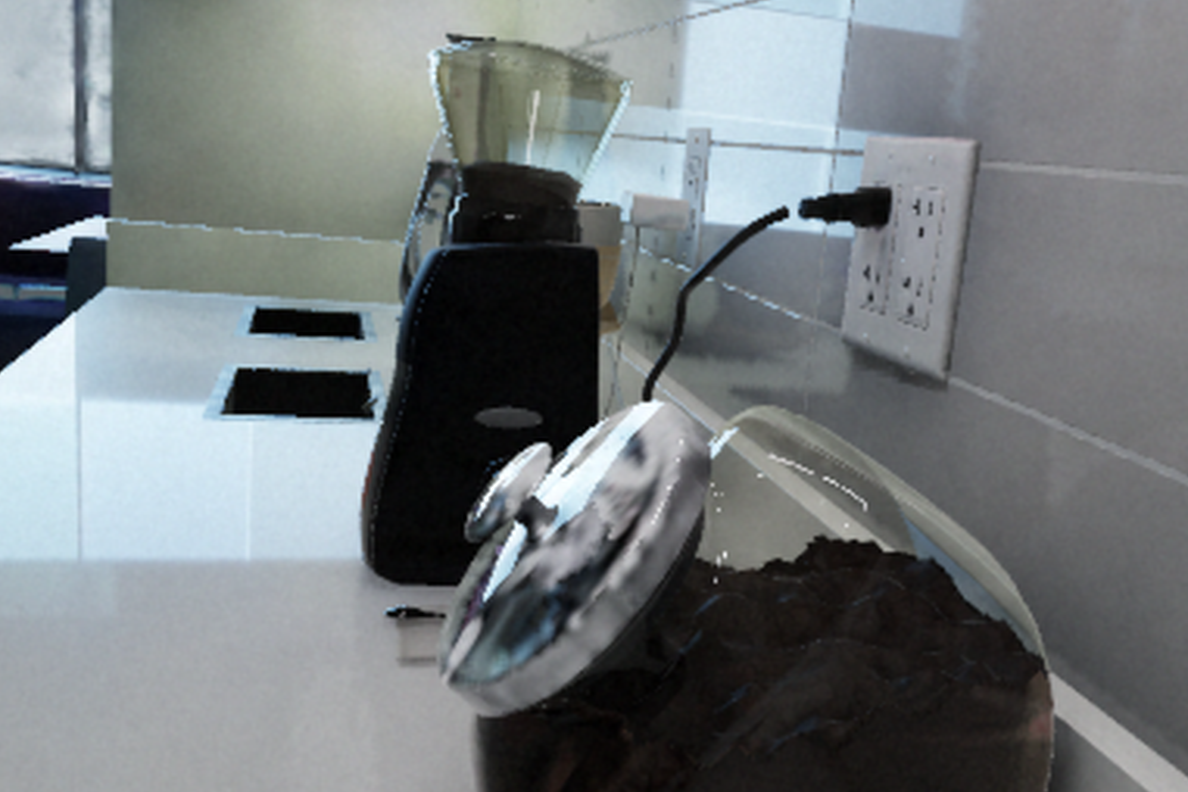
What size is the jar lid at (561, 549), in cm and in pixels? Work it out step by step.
Physical span: about 12.7 cm
Edges: (442, 683), (682, 414)
Span in the image = sqrt((682 - 442)^2 + (683 - 414)^2) = 361 px
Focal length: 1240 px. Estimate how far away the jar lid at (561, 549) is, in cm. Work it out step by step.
Depth = focal length * physical span / span in the image = 1240 * 12.7 / 361 = 43.6 cm
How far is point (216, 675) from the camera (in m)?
0.66
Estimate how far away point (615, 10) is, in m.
1.33
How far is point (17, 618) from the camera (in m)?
0.71
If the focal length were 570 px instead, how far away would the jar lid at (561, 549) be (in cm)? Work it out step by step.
Depth = focal length * physical span / span in the image = 570 * 12.7 / 361 = 20.1 cm
